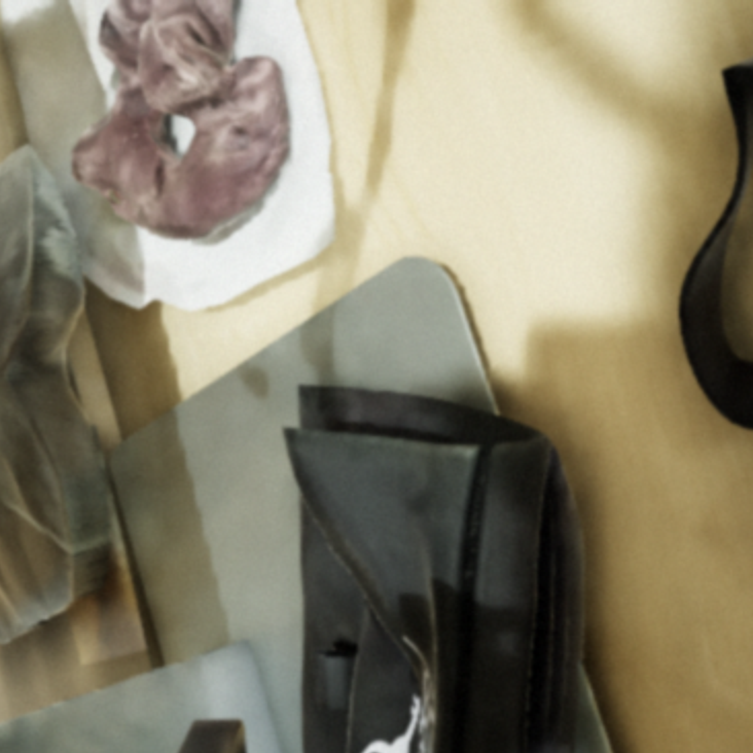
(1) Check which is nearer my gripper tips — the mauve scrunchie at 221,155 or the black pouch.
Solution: The hand is nearer to either the mauve scrunchie or the black pouch, and that one is the black pouch.
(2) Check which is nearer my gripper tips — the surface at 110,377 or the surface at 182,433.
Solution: The hand is nearer to either the surface at 110,377 or the surface at 182,433, and that one is the surface at 182,433.
